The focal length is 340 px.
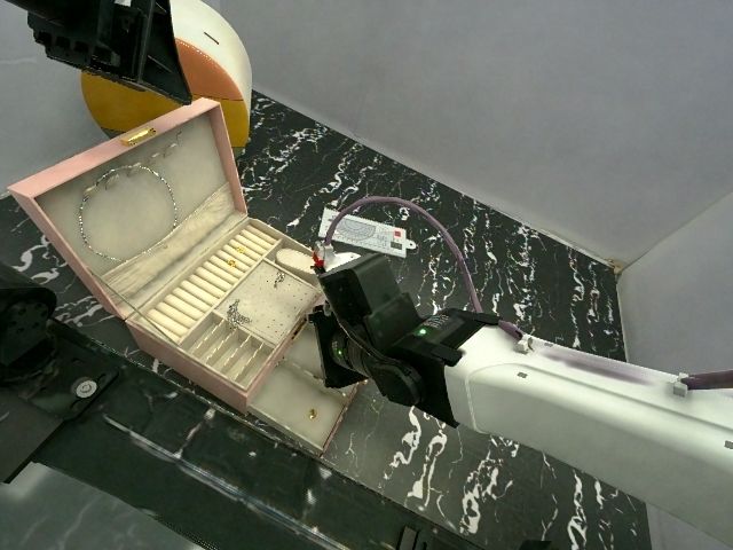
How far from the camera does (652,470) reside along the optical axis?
0.155 meters

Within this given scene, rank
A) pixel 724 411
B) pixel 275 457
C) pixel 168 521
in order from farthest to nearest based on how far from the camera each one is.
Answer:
1. pixel 275 457
2. pixel 168 521
3. pixel 724 411

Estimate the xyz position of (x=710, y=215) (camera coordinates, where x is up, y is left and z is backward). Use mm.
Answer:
(126, -733, -735)

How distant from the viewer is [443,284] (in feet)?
2.247

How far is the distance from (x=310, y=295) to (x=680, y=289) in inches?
29.07

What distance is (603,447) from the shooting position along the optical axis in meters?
0.170

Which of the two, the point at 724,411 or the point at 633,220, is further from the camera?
the point at 633,220

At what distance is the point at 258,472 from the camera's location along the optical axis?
1.378ft

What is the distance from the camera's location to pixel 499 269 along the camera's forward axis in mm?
758

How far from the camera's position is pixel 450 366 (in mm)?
225

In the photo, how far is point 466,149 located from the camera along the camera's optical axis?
84.9 cm

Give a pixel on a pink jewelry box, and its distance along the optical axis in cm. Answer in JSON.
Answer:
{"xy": [127, 201], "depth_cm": 38.1}

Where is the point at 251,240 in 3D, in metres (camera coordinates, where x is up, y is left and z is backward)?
(0.054, 0.178, -0.534)

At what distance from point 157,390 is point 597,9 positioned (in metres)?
0.913

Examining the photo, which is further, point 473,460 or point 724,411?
point 473,460

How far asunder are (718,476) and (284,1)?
97.4 centimetres

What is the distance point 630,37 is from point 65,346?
99.0 centimetres

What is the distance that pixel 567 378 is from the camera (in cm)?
18.7
